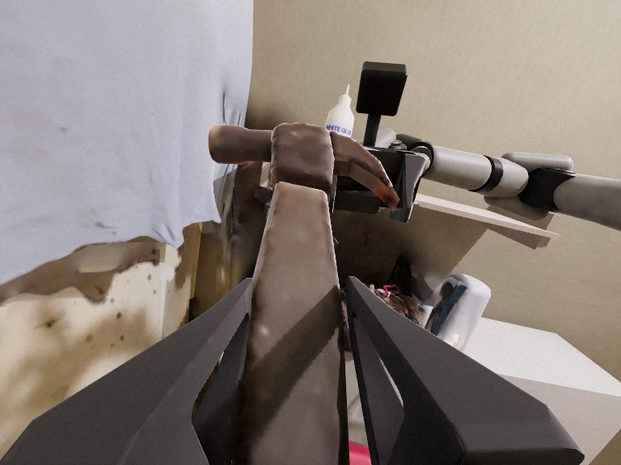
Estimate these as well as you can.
Q1. What's the camera depth reading for point (212, 77)? In cm, please. Tell me briefly.
A1. Around 52.0 centimetres.

Q2. Please determine how far apart point (277, 352) and point (212, 77) are. In cm, please. Tell me briefly.
A2. 58.1 centimetres or so.

Q3. Please tell me the depth of point (165, 58) as seen from the camera. In cm, please. Tell me briefly.
A3. Roughly 37.0 centimetres from the viewpoint.

